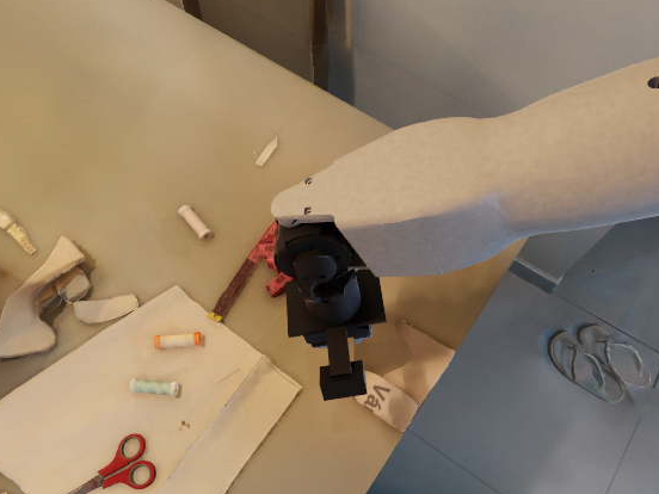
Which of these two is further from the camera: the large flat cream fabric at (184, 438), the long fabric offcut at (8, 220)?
That would be the long fabric offcut.
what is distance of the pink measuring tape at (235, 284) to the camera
It's about 72.7 cm away.
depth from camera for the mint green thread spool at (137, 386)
I'd say 65.8 cm.
